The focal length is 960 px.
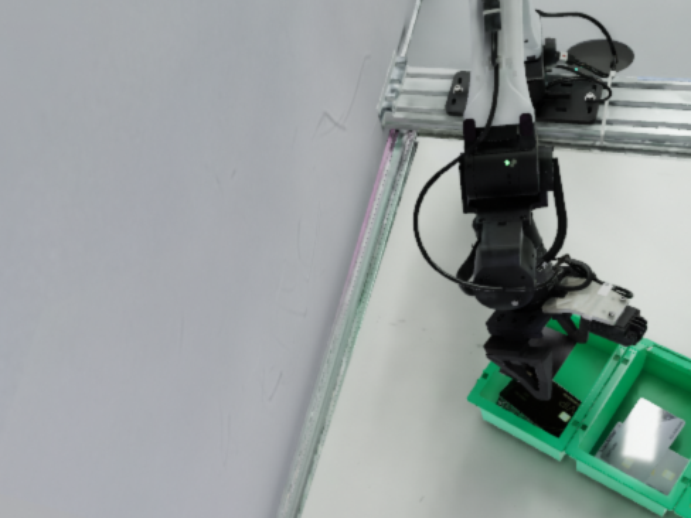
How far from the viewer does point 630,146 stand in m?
1.314

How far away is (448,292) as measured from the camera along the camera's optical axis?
1.260m

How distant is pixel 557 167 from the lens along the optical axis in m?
0.938

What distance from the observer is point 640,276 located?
1.214 metres

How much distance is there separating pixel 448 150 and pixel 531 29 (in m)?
0.247

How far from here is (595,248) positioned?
4.088 ft

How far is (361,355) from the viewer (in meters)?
1.242

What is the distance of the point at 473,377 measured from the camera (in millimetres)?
1195

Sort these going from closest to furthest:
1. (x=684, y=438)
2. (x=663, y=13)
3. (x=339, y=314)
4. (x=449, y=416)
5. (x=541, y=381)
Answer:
(x=541, y=381)
(x=684, y=438)
(x=449, y=416)
(x=339, y=314)
(x=663, y=13)

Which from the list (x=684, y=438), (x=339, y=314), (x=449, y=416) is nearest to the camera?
(x=684, y=438)

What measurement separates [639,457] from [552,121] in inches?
18.85

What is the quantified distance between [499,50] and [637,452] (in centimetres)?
47.2

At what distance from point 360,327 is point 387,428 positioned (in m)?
0.148

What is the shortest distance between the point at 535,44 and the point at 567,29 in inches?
9.82

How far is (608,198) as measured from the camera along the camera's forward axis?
50.26 inches

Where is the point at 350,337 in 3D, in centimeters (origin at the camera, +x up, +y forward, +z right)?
(-10.5, 127.0, 0.6)

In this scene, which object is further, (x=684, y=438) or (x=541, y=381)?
(x=684, y=438)

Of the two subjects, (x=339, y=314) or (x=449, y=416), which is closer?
(x=449, y=416)

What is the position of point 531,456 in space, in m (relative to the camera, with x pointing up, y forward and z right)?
(-0.233, 1.131, 0.217)

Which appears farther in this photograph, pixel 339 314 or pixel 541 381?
pixel 339 314

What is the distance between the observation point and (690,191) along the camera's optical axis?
1256mm

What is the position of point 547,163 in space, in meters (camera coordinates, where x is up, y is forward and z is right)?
(0.087, 0.928, 0.186)

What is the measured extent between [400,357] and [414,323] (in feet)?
0.164
